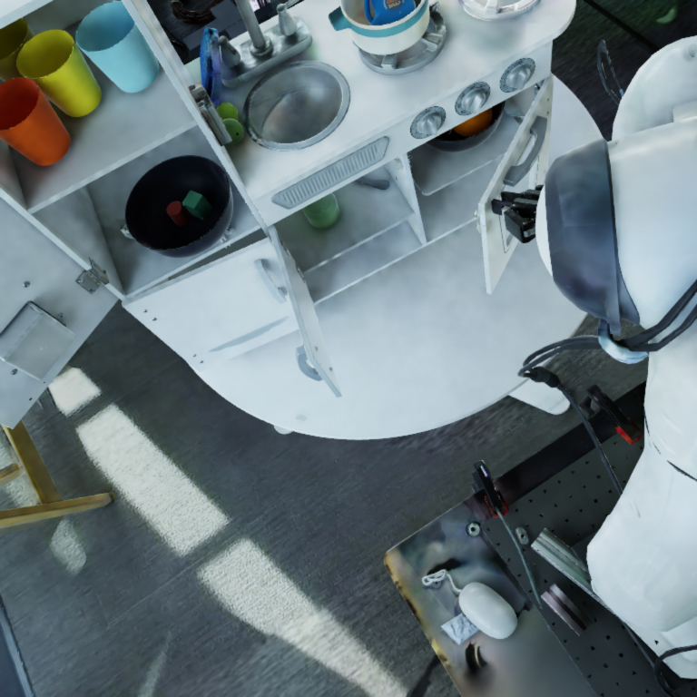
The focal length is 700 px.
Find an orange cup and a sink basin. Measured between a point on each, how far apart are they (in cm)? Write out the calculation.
Orange cup: pixel (34, 116), depth ≈ 81.2 cm
Sink basin: pixel (296, 95), depth ≈ 110.0 cm
Offset in the image plane ≈ 31.2 cm
Depth offset = 110.0 - 81.2 = 28.8 cm
Straight-line distance = √(offset in the image plane² + depth offset²) = √(31.2² + 28.8²) = 42.5 cm
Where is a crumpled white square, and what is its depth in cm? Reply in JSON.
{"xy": [458, 623], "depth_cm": 98.7}
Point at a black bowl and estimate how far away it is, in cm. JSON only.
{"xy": [166, 242], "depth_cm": 109.7}
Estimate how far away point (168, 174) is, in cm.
110.0
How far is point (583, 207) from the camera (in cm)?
40.5
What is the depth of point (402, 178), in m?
1.181
